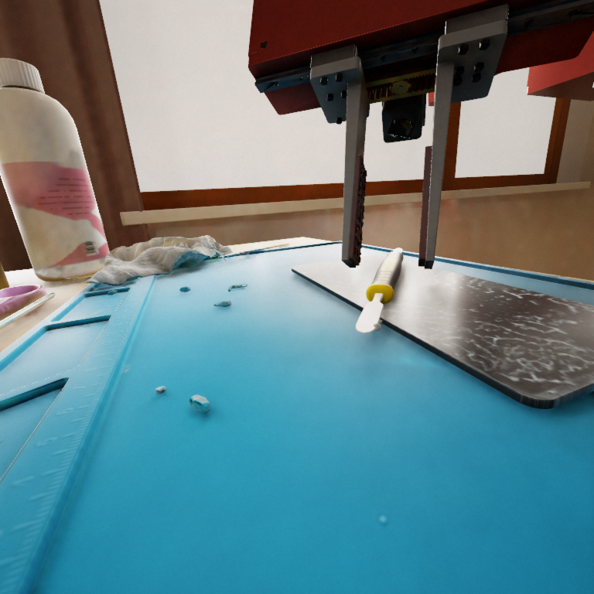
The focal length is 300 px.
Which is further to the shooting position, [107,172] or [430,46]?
[107,172]

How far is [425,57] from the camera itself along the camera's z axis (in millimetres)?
153

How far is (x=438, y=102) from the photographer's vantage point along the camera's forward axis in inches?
5.41

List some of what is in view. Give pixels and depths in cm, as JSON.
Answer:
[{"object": "rag", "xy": [162, 249], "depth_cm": 24.0}]

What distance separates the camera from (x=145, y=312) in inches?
5.72

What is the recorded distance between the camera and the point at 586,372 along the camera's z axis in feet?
0.231

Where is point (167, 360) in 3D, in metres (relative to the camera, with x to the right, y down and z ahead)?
(-0.042, 0.021, 0.096)

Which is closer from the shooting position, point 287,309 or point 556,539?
point 556,539

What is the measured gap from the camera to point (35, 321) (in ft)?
0.506

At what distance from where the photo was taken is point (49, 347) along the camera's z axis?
112 mm

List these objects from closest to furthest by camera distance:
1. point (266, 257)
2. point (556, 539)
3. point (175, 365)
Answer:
point (556, 539) < point (175, 365) < point (266, 257)

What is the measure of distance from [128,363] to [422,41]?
7.36 inches

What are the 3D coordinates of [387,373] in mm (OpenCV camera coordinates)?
(25, 21, 80)

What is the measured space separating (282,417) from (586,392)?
6.8 centimetres

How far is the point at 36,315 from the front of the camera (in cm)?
16.3

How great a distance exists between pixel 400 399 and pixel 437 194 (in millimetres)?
104

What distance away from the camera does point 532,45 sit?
0.141 m

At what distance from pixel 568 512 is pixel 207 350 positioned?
92 mm
